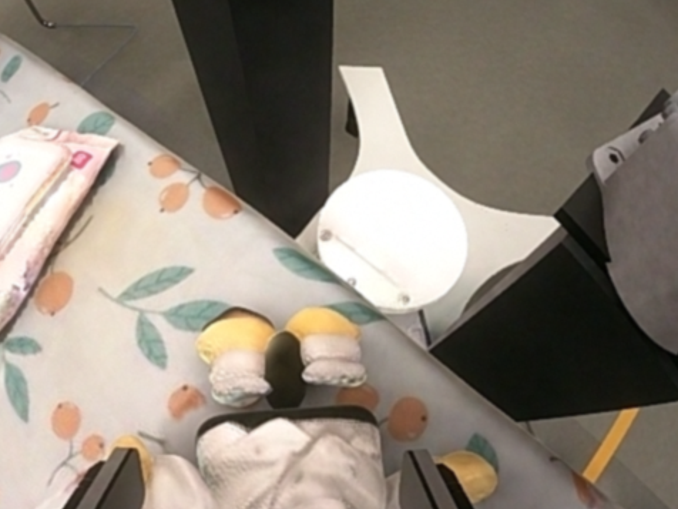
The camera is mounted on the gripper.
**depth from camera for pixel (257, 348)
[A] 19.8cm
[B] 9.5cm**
[A] 19.8cm

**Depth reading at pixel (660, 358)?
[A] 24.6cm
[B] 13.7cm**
[A] 24.6cm

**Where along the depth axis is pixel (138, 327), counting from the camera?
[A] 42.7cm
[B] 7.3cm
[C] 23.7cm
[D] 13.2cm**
[C] 23.7cm

